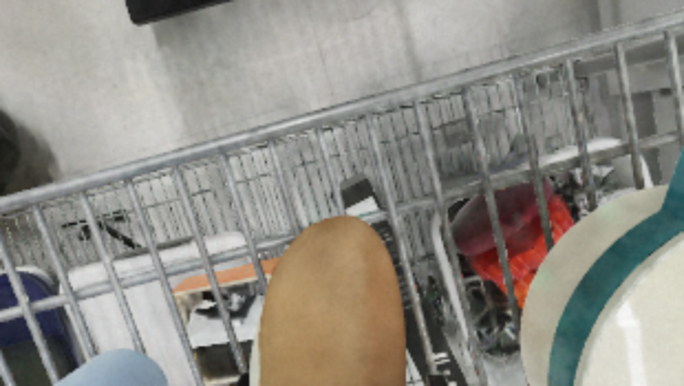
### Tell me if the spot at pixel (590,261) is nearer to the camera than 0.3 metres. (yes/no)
Yes.

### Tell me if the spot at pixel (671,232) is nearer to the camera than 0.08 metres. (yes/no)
No.

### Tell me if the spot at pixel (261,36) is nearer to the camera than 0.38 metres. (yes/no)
No.

